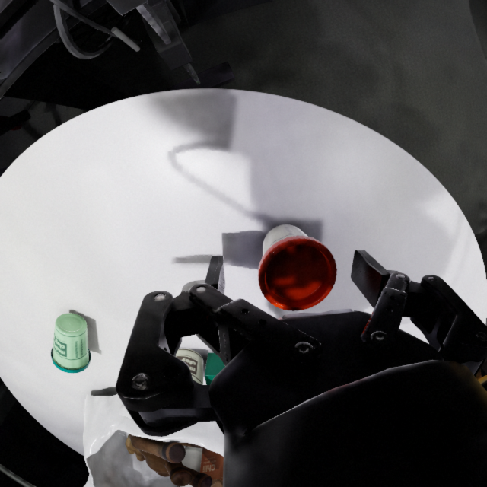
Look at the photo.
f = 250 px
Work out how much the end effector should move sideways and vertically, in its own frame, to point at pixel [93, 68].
It's 28.5 cm left and 23.9 cm up in the gripper's frame.
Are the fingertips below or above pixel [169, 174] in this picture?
In the picture, the fingertips are below pixel [169, 174].
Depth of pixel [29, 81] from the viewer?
I'd say 19.2 cm.
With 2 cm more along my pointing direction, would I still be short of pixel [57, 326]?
nope
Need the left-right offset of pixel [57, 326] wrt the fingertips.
Best guess: 22.5 cm left.
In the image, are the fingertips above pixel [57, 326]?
Yep.
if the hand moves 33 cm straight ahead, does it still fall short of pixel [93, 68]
nope
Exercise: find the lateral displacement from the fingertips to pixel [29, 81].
30.3 cm left, approximately.
